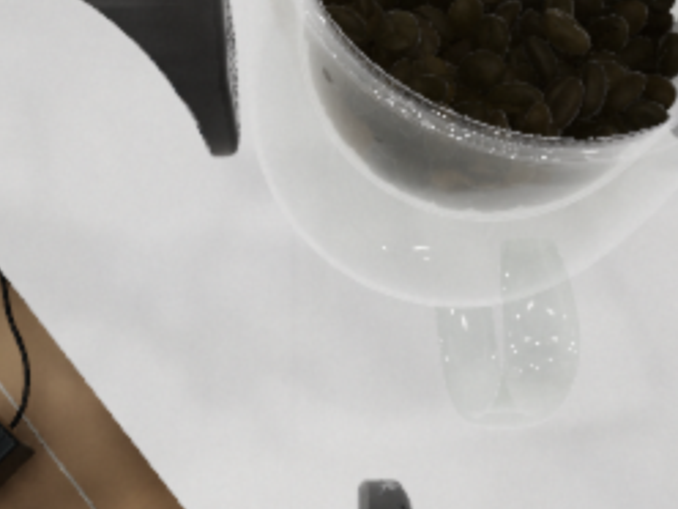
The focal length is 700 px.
| nearer to lens (the surface at [187, 184] / the clear coffee cup at [520, 247]) | the clear coffee cup at [520, 247] |
| closest to lens, the surface at [671, 504] or the surface at [45, 381] | the surface at [671, 504] |
| the surface at [116, 472] distance to camera | 976 millimeters |
